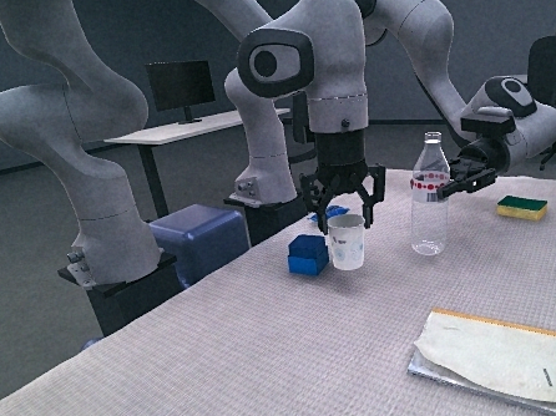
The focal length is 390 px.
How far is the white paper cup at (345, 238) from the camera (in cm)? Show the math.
True span ≈ 9.8 cm
Edges: (345, 214), (345, 269)
Span in the image = 269 − 214 = 55 px
Depth = focal length × true span / span in the image = 390 × 9.8 / 55 = 69.5 cm
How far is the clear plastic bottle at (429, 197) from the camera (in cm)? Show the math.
True span ≈ 22.3 cm
Edges: (428, 255), (432, 132)
Span in the image = √((432 − 428)² + (255 − 132)²) = 123 px
Depth = focal length × true span / span in the image = 390 × 22.3 / 123 = 70.7 cm
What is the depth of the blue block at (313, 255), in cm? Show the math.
True span ≈ 8.5 cm
Edges: (287, 255), (329, 255)
Span in the image = 329 − 287 = 42 px
Depth = focal length × true span / span in the image = 390 × 8.5 / 42 = 78.9 cm
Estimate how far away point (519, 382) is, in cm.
46.3
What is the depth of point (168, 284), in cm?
87.1
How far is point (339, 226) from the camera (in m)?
0.68
